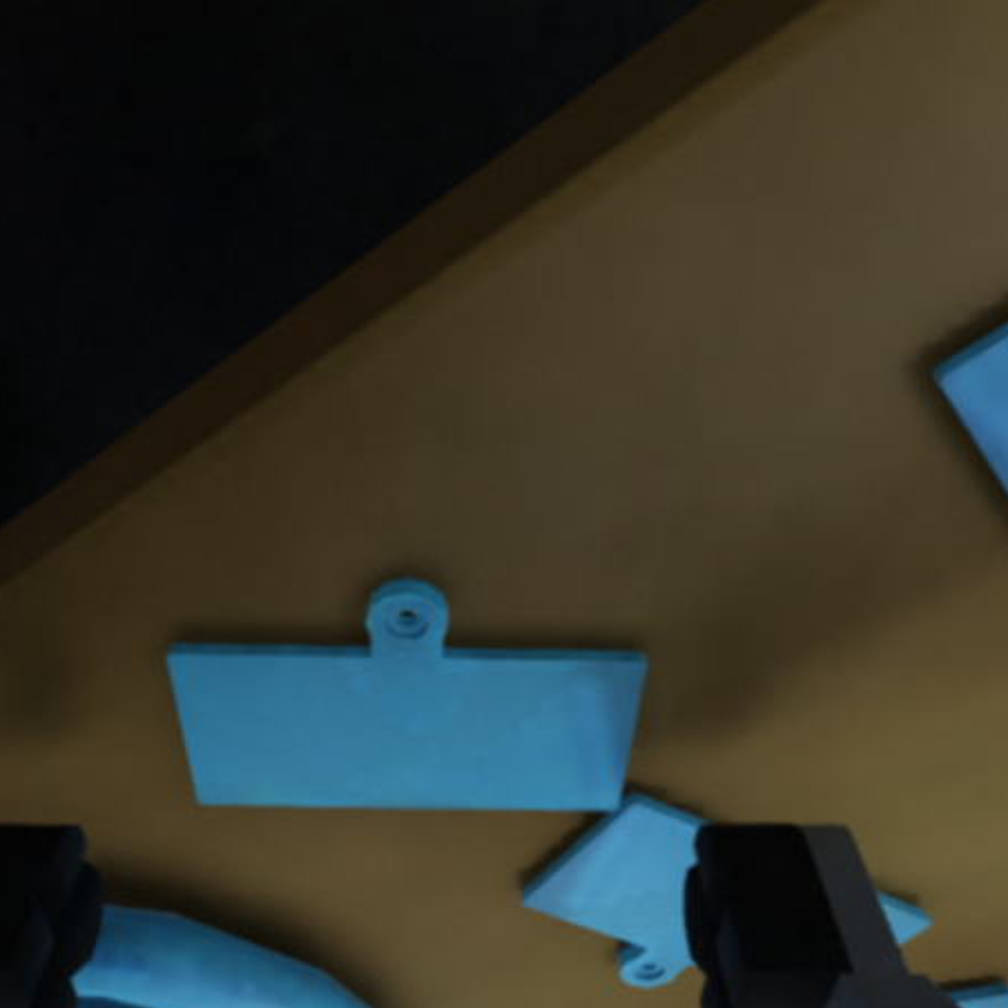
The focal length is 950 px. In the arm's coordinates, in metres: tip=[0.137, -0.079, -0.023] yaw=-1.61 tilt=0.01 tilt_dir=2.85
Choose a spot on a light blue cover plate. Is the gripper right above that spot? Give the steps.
Light blue cover plate: pixel (335, 745)
Spot straight below the gripper: (397, 762)
Offset right in the image ~ -0.007 m
Offset up in the image ~ 0.003 m
Image right, in the arm's axes = (cos(yaw), sin(yaw)) = (cos(-1.61), sin(-1.61)) = (-0.039, -0.999)
Image up, in the arm's axes = (-sin(yaw), cos(yaw)) = (0.999, -0.039)
Move = offset right * image right + offset up * image up = -0.007 * (-0.039, -0.999) + 0.003 * (0.999, -0.039) = (0.003, 0.007) m
New position = tip + move = (0.137, -0.079) + (0.003, 0.007) = (0.140, -0.072) m
Distance to move = sqrt(0.003**2 + 0.007**2) = 0.008 m
Lined up (within 0.02 m)? 0.008 < 0.02, so yes
